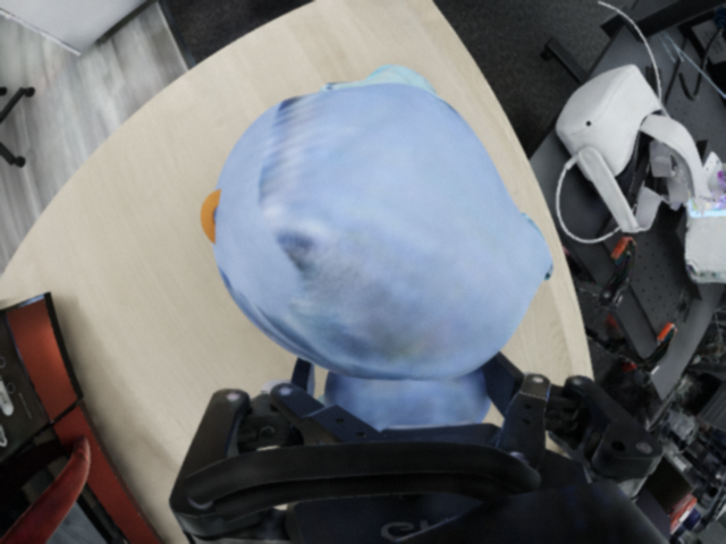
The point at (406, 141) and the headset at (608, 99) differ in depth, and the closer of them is the point at (406, 141).
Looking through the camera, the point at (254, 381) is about 22.8 cm away.
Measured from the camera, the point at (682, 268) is 32.1 cm away.
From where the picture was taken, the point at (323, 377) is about 23.0 cm away.
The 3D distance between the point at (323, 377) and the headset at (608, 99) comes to 38.0 cm.
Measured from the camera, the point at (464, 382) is 13.8 cm away.
